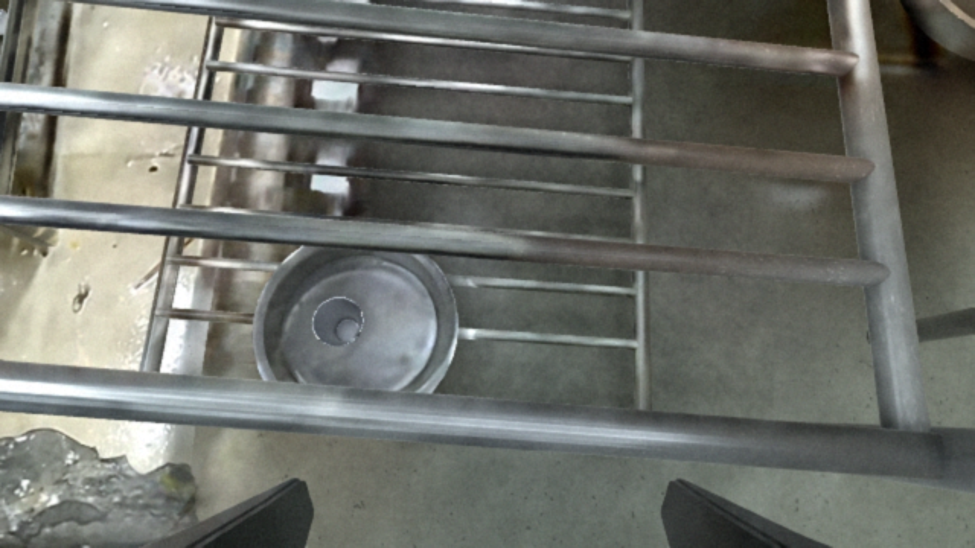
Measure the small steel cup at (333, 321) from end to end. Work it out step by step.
Actual size ≈ 6.4 cm
Edges: (312, 321), (364, 321)
Apparent size = 364 − 312 = 52 px
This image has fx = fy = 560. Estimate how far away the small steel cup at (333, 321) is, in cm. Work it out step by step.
Distance = focal length × actual size / apparent size = 560 × 6.4 / 52 = 68.9 cm
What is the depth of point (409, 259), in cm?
77.8
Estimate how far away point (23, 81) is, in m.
0.836
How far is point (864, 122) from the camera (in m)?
0.375
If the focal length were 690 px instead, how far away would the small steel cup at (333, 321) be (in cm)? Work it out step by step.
Distance = focal length × actual size / apparent size = 690 × 6.4 / 52 = 84.9 cm
